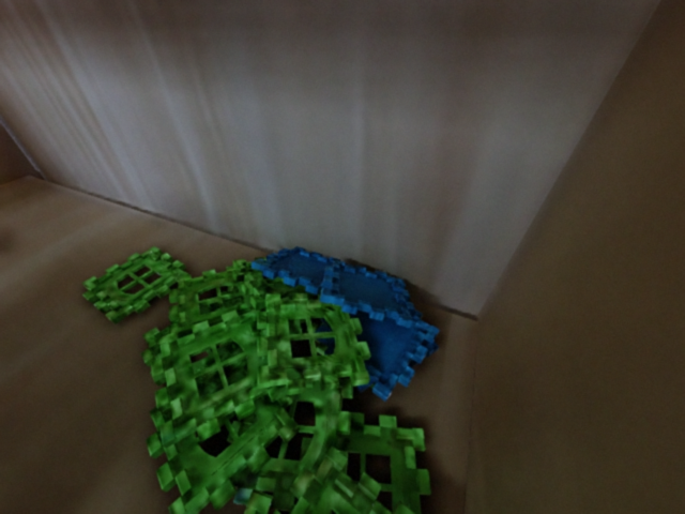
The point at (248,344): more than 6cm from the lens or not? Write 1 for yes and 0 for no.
1

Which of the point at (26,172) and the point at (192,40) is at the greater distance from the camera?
The point at (26,172)

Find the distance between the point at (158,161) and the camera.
21.5cm

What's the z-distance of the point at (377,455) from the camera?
11.8cm

